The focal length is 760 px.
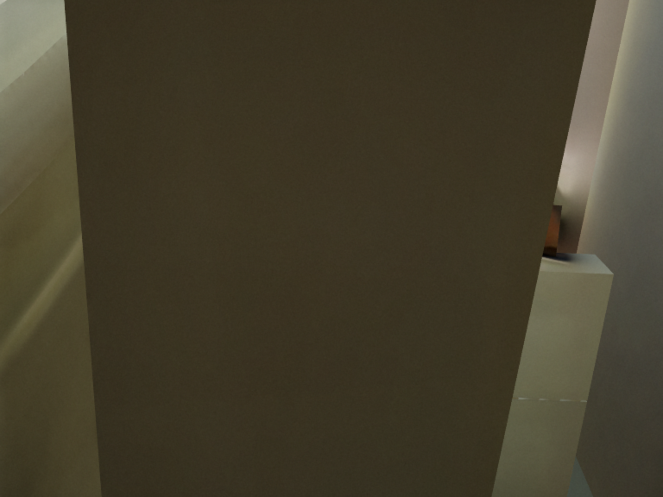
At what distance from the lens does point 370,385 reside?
1.18 inches

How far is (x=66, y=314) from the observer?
0.113 meters

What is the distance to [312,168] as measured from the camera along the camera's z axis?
26 mm

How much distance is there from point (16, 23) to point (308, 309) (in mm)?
158

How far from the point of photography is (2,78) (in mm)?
157

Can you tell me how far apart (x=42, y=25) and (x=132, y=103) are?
170 millimetres

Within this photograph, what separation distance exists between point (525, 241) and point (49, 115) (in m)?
0.102

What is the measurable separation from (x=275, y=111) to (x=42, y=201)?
0.083 metres

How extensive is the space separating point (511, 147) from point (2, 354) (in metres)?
0.084

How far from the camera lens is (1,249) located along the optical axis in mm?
90

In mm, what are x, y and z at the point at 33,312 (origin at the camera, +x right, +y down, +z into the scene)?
(-40, 9, 101)

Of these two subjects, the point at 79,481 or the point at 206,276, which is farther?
the point at 79,481

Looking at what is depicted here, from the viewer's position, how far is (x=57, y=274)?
10.8 cm

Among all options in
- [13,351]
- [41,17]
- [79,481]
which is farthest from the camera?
[41,17]

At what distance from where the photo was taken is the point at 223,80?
0.98 inches

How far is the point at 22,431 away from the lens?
0.334ft

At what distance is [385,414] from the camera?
0.100ft

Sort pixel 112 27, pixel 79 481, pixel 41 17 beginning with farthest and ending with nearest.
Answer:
pixel 41 17 → pixel 79 481 → pixel 112 27

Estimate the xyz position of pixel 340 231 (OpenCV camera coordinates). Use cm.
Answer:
(0.0, -0.1, 2.7)

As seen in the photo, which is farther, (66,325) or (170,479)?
(66,325)

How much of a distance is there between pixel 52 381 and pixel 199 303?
0.091 meters

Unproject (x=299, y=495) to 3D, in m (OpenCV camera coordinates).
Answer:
(-0.001, 0.011, 0.032)

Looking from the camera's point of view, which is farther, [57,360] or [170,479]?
[57,360]
